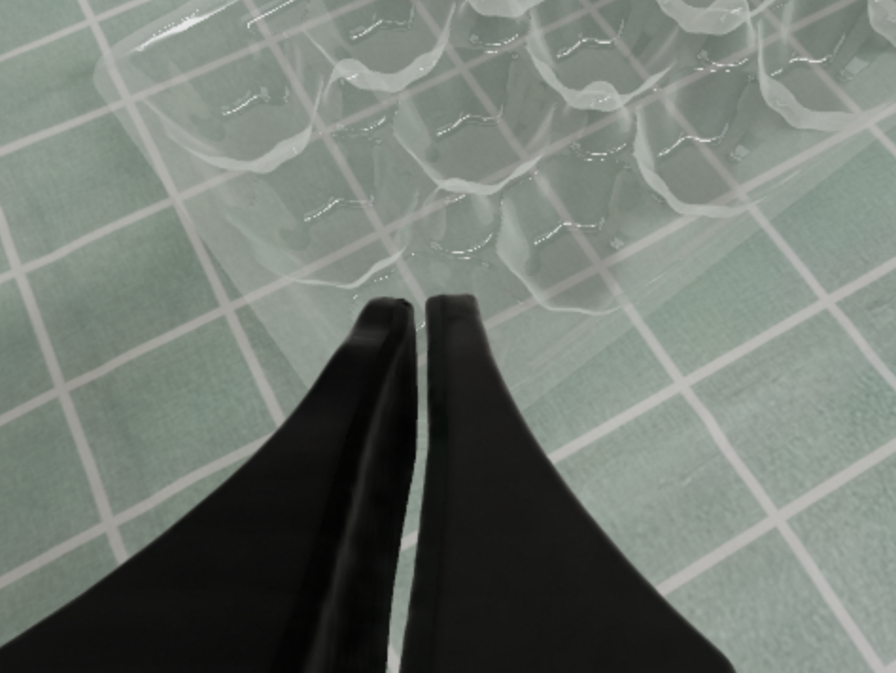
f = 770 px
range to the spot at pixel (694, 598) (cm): 17.8
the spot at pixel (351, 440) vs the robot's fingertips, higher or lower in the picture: lower
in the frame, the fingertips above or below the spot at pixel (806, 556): above
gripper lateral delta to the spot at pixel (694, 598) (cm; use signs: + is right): 5.8
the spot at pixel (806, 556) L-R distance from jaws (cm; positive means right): 8.5
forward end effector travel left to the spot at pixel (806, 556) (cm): 2.3
